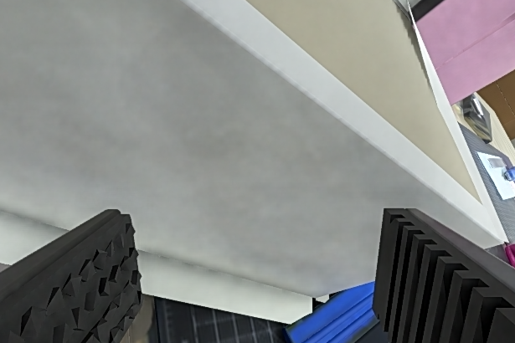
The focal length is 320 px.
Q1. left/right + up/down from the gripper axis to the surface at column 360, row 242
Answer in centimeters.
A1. Right by 3.6 centimeters, down by 1.6 centimeters

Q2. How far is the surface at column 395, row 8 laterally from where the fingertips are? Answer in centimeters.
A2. Right by 7.2 centimeters

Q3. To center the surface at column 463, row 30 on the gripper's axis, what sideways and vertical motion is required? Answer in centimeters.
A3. Right by 22.0 centimeters, up by 10.9 centimeters

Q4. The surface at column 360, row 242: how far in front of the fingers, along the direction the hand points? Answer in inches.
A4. 1.8 inches

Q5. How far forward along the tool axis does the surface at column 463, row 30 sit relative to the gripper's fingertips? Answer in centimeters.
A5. 34.8 centimeters

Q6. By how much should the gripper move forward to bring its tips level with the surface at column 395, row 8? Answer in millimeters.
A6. 143 millimeters

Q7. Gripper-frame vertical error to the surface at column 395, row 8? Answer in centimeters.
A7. Up by 8.2 centimeters

